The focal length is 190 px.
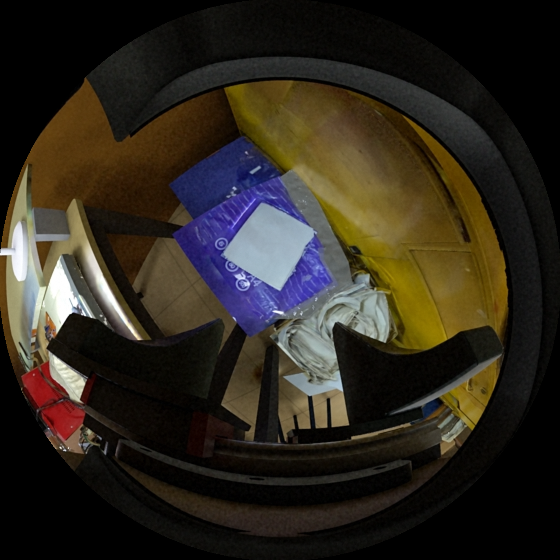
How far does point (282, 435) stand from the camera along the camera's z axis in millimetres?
755

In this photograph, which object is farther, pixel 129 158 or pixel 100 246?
pixel 129 158

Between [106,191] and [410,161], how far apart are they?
2.647 feet

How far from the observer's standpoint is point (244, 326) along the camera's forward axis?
58.5 centimetres

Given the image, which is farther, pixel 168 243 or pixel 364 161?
pixel 168 243

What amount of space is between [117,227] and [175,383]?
464 mm

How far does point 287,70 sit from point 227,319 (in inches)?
42.04

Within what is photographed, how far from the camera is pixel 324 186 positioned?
17.26 inches

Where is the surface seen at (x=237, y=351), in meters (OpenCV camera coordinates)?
(-0.119, 0.202, 0.511)

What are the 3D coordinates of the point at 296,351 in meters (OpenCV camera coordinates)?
(0.047, 0.201, 0.518)

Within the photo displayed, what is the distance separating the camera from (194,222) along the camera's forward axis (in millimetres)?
548

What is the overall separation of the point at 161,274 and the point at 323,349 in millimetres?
956

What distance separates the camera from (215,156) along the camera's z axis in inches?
22.23

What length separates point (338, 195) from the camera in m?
0.41

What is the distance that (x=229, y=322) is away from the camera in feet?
3.33

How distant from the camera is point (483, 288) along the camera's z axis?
0.16 meters

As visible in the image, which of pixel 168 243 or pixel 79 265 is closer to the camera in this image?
pixel 79 265

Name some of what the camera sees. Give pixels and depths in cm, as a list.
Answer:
- pale grey paper sheet [265,245]: 54.4 cm
- purple wrapped packs [307,287]: 55.9 cm
